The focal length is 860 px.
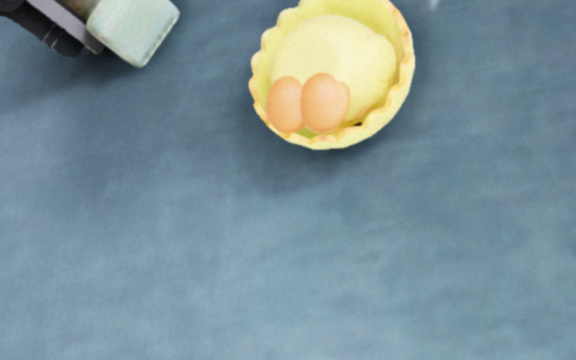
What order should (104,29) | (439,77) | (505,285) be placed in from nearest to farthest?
(505,285) < (439,77) < (104,29)

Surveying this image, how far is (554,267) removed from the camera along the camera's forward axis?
0.201m

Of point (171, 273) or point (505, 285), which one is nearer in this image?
point (505, 285)

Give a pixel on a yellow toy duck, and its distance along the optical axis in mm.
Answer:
(335, 92), 211 mm

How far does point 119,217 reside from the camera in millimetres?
264

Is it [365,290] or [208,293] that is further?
[208,293]

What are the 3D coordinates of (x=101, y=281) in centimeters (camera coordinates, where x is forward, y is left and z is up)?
(25.8, 5.6, -3.1)

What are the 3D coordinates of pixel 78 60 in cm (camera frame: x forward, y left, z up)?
(29.8, 7.3, 4.2)

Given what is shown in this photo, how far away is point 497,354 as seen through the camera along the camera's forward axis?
200 millimetres

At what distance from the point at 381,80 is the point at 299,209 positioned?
4.4 centimetres

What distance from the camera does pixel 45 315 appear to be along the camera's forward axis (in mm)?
263

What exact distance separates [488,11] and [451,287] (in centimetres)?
7.6

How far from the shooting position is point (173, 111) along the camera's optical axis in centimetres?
27.0

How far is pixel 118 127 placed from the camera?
0.911 ft

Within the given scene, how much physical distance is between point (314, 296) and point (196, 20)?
105mm

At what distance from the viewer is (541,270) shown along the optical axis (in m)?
0.202

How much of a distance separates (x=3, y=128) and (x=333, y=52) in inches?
5.64

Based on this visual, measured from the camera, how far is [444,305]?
0.209 meters
